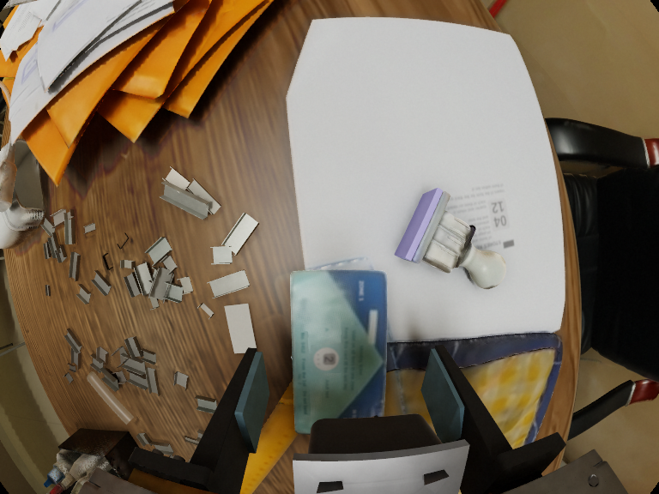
far object the hand stamp at (439, 248) vs point (227, 348)	point (227, 348)
depth of point (51, 340) (inches)	6.9
viewer distance to the blue card at (332, 304) (inches)	6.9
point (613, 239) camera range (inches)	18.0
the hand stamp at (439, 248) distance from the blue card at (332, 304) (inches)	2.9
